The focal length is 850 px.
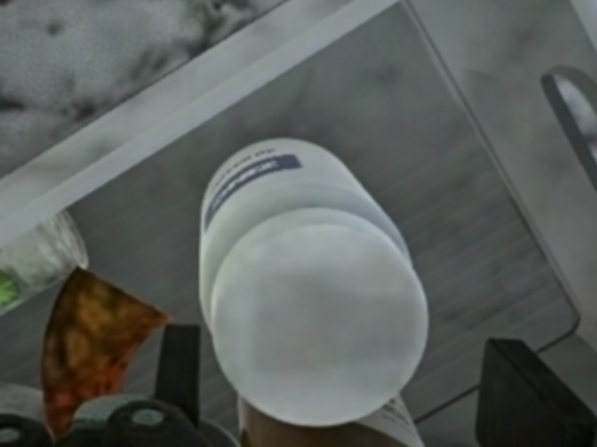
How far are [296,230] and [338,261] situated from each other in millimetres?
11

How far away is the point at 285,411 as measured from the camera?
18.9 cm

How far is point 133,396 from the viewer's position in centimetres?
13.6

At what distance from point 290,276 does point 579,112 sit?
0.148 m

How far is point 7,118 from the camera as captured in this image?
10.41 inches

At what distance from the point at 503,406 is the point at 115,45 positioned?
0.542ft

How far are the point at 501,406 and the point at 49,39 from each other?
17.7 cm

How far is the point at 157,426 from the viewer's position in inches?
4.56

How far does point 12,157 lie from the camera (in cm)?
26.8

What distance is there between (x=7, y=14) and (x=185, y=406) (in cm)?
17.4

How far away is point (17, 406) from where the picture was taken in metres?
0.263

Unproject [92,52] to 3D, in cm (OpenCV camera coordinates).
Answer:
(-6.5, -5.4, 26.2)

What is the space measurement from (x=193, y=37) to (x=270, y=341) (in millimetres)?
119

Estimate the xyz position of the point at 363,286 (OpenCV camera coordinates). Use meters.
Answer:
(0.014, 0.013, 0.183)

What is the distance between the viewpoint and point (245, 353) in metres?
0.184

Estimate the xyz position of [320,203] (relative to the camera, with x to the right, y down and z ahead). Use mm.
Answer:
(5, -5, 199)

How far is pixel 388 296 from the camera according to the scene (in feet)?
0.605

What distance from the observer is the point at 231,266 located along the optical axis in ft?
0.594
